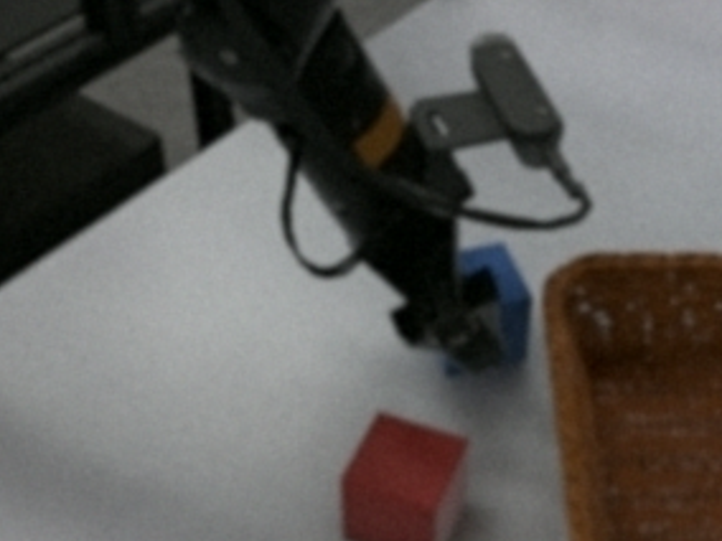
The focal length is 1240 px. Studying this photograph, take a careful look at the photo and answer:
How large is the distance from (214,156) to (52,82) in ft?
0.446

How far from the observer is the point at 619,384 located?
0.667 metres

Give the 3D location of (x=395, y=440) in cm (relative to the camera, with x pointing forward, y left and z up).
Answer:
(59.4, -1.7, -8.1)

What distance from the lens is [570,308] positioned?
65.9 cm

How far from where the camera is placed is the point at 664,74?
0.906 metres

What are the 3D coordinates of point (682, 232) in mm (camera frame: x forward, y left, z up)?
(775, -203, 24)

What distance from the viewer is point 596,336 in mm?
676

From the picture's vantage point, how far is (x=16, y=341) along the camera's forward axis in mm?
717

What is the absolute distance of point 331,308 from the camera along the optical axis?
73.1cm

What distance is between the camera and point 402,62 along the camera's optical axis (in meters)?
0.924

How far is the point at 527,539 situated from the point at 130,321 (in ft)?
0.872

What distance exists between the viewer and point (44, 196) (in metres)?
1.165

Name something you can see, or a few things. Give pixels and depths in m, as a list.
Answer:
- red cube (415, 509): 0.568 m
